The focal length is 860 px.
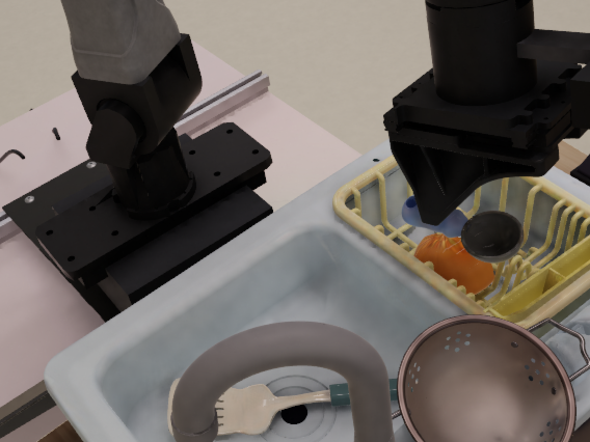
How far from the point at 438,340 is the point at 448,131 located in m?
0.12

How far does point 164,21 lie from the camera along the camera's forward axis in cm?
60.5

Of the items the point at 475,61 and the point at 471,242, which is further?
the point at 471,242

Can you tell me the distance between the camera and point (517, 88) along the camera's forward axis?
0.47 m

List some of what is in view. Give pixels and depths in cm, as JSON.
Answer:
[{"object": "beige spatula", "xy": [251, 419], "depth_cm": 59.9}, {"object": "metal colander", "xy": [486, 429], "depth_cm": 50.4}, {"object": "yellow dish drainer", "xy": [554, 292], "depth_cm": 56.7}, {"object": "blue-handled utensil", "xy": [494, 238], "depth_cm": 56.1}]

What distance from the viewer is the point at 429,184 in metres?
0.54

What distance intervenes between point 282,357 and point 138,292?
0.36 metres

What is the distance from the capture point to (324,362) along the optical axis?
0.34 meters

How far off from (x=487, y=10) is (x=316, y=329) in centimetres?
20.2

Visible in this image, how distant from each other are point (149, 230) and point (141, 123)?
11.0cm

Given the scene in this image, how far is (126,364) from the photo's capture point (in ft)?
1.95

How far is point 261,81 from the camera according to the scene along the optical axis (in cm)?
97.2

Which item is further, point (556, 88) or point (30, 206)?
point (30, 206)

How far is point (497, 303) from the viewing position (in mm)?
560

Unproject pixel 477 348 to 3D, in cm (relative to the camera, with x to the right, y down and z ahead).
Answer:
(10.9, 7.6, 51.9)

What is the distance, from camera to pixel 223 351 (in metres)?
0.34

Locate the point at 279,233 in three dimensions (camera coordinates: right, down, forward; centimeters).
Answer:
(-1.1, 1.0, 64.2)

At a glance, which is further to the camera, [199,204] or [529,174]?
[199,204]
